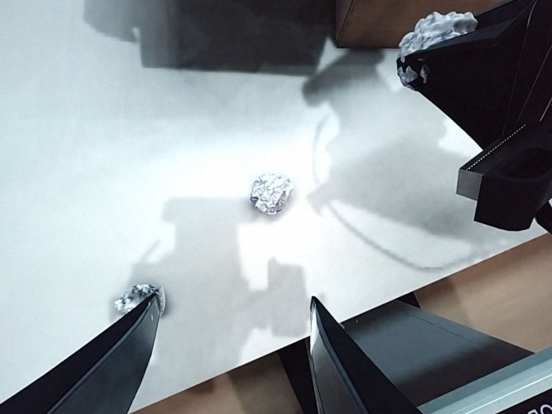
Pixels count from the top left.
the surface at 200,180 z distance from camera (mm) = 207
the surface at 294,221 z distance from camera (mm) = 210
the surface at 255,230 z distance from camera (mm) = 207
the surface at 432,372 z distance from camera (mm) = 422
